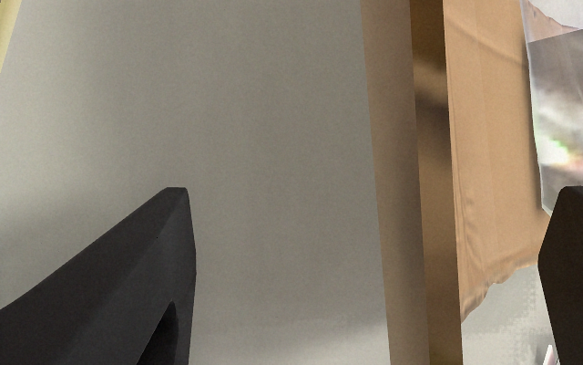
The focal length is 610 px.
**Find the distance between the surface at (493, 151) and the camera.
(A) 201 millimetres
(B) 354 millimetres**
(A) 201 millimetres

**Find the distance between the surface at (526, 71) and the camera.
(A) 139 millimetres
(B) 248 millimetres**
(B) 248 millimetres

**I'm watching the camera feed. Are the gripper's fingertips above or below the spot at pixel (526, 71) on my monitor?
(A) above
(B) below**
(B) below

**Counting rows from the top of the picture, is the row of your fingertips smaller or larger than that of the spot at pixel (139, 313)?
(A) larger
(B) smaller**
(B) smaller

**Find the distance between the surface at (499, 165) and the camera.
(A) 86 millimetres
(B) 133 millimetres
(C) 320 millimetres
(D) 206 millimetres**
(D) 206 millimetres

